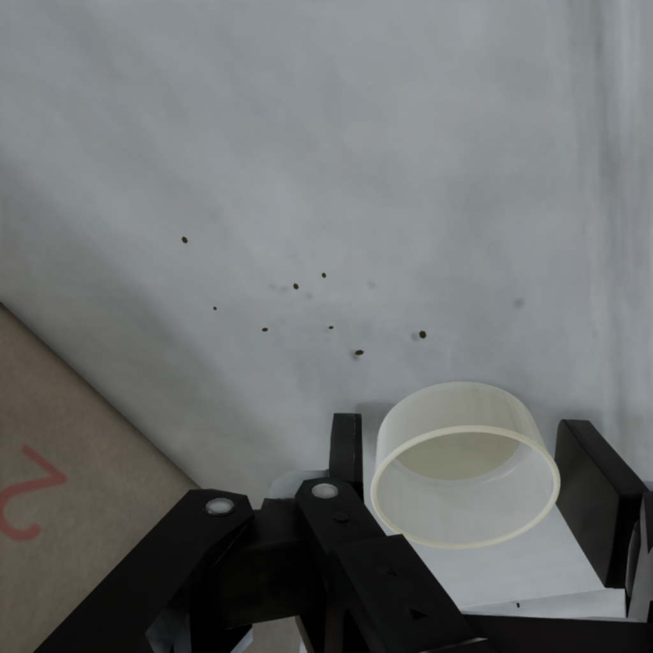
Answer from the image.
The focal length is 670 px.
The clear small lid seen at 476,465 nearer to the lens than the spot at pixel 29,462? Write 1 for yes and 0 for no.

0

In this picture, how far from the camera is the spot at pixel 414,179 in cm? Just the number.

13.3

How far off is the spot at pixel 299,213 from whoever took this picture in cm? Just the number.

13.9

